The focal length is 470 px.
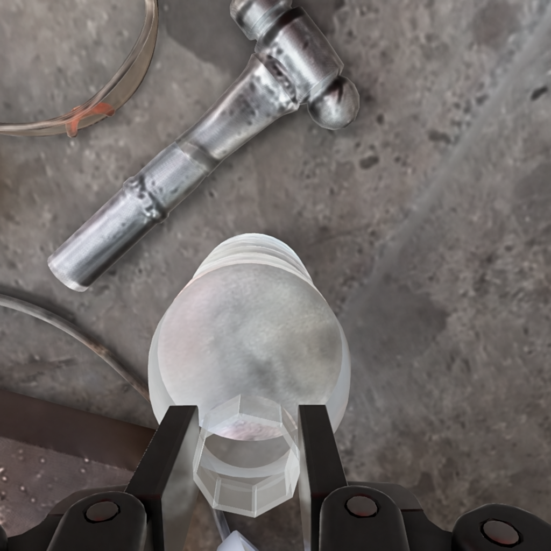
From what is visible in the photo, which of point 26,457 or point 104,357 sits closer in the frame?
point 26,457

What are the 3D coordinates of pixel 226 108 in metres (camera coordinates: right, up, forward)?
(-0.029, 0.101, 0.287)

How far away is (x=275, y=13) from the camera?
27.6cm

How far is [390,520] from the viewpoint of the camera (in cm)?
6.7

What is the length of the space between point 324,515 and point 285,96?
10.09 inches

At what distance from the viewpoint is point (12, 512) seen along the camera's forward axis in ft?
1.01

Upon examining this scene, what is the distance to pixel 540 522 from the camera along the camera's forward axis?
66 mm

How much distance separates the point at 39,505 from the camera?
0.31 metres

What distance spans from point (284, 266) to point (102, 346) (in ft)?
0.67

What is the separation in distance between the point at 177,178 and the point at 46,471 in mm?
203

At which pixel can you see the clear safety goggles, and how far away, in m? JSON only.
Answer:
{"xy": [134, 63], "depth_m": 0.283}

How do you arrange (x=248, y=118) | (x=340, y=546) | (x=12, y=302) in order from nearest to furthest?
(x=340, y=546) < (x=248, y=118) < (x=12, y=302)

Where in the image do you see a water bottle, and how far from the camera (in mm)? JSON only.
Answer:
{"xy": [256, 326], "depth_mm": 137}

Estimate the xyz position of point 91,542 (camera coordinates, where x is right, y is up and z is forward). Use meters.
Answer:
(-0.024, -0.035, 0.063)

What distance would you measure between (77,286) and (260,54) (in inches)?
7.33

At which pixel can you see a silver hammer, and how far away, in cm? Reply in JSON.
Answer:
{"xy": [165, 181], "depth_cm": 29.2}

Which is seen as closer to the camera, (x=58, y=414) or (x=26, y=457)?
(x=26, y=457)

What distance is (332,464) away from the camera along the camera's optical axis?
87mm

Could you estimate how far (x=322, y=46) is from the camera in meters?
0.28

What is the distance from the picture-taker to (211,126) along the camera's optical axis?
289 millimetres
